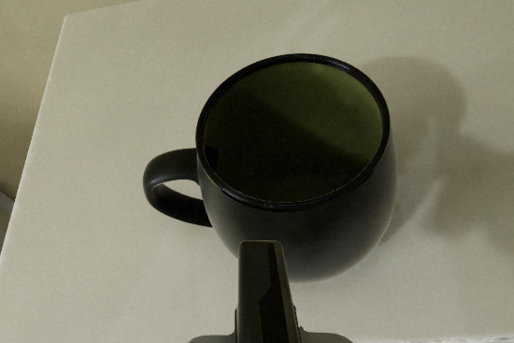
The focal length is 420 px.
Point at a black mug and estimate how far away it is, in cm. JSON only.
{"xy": [307, 151], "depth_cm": 28.2}
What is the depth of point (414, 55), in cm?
33.3
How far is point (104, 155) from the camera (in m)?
0.347
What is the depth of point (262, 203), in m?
0.168
